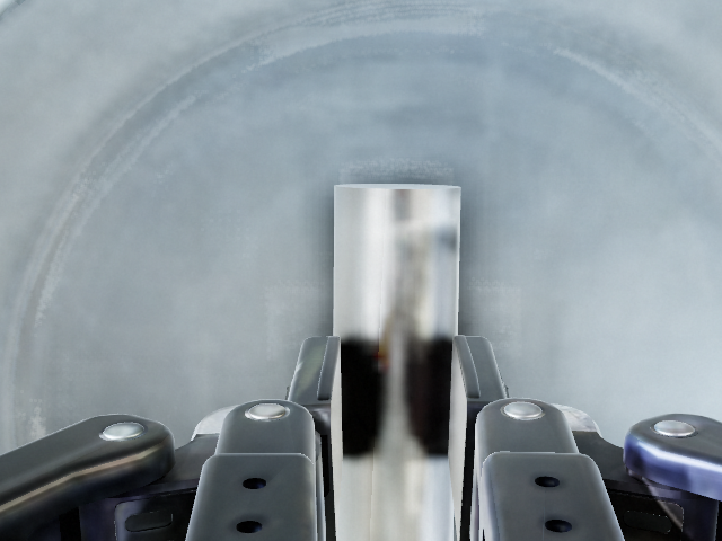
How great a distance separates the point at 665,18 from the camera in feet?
0.53

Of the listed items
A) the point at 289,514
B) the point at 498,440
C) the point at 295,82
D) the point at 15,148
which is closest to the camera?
the point at 289,514

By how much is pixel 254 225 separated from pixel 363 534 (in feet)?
0.20

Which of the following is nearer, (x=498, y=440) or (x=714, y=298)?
(x=498, y=440)

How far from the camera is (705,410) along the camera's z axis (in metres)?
0.19

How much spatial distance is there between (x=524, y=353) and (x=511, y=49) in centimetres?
5.8

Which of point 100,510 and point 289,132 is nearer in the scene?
point 100,510

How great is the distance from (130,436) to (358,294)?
0.184ft

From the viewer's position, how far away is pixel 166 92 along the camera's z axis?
0.18 m

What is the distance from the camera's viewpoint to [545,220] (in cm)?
19.0

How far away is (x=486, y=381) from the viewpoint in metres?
0.15

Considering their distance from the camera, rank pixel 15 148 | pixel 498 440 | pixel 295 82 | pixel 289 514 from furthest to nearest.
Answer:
pixel 295 82
pixel 15 148
pixel 498 440
pixel 289 514

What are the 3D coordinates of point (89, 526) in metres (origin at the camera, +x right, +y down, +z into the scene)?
(-0.033, 0.031, 0.123)

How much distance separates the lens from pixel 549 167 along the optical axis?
0.618 ft

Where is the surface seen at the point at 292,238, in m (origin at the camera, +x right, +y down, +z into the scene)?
(-0.013, -0.006, 0.193)

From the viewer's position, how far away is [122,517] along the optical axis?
12.0cm

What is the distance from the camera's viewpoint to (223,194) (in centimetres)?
19.1

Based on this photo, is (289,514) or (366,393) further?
(366,393)

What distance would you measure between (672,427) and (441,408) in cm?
5.6

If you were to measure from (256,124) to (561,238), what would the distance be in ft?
0.20

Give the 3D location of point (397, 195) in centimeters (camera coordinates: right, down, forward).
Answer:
(0.6, -1.2, 16.4)

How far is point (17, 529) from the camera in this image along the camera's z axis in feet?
0.35

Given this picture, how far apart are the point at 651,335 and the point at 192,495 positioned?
0.342 ft
